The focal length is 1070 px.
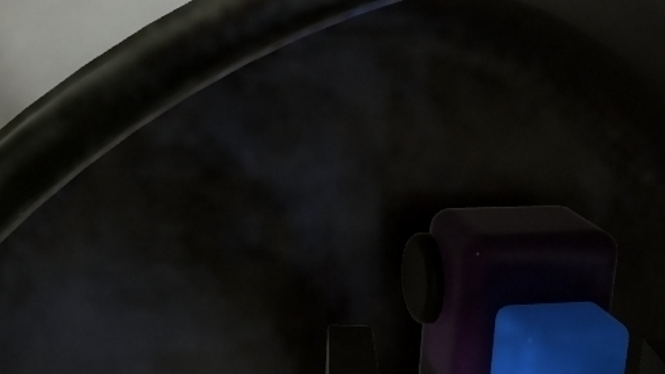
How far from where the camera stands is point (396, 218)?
17.1 centimetres

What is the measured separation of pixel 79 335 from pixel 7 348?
0.035 feet

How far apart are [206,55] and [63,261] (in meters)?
0.092

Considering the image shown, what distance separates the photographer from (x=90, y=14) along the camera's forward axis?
6.00 inches

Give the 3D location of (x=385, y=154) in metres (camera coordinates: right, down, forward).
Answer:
(0.008, -0.005, 0.168)

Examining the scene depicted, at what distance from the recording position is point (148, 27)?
0.237 ft

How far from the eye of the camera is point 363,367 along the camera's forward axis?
0.491ft

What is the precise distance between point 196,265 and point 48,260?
0.022m

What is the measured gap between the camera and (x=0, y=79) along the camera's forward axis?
0.497ft

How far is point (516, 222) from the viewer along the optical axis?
0.159m

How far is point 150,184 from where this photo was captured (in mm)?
158

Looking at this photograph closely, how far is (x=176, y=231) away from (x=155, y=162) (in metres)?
0.011

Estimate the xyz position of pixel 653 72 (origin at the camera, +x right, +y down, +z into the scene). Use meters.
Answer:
(0.047, -0.017, 0.160)

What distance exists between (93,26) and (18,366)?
52 mm

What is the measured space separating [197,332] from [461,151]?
0.165 ft

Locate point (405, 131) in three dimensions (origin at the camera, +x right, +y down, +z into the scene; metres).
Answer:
(0.011, -0.009, 0.168)

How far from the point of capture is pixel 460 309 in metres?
0.154

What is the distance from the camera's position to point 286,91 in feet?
0.527
